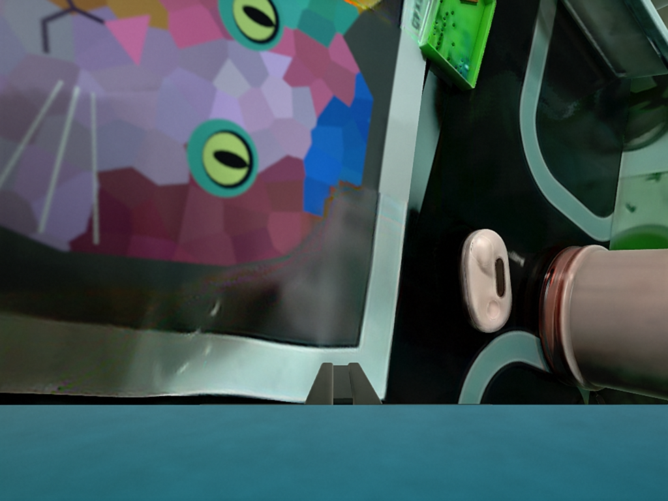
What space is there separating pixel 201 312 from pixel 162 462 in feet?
0.436

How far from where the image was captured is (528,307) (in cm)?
31.9

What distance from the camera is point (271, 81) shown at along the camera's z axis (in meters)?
0.198

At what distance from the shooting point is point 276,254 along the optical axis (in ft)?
0.641

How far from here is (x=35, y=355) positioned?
0.142m

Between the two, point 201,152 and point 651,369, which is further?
point 651,369

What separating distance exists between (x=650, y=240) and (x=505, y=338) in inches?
7.76

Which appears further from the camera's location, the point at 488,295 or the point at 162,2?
the point at 488,295

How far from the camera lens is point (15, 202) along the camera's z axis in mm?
141

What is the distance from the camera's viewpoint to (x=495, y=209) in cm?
29.9

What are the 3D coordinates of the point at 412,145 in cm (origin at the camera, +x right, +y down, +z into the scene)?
(4.7, -6.2, 25.0)

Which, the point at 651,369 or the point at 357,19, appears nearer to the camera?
the point at 357,19

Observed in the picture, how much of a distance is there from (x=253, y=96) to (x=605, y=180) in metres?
0.362

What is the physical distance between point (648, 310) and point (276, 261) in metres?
0.243

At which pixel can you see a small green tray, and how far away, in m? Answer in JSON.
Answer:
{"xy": [455, 42], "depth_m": 0.275}

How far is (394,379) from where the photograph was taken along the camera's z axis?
0.782ft

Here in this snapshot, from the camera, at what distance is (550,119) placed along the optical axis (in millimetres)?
346

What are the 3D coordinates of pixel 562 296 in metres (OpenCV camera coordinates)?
(0.169, 0.034, 0.312)
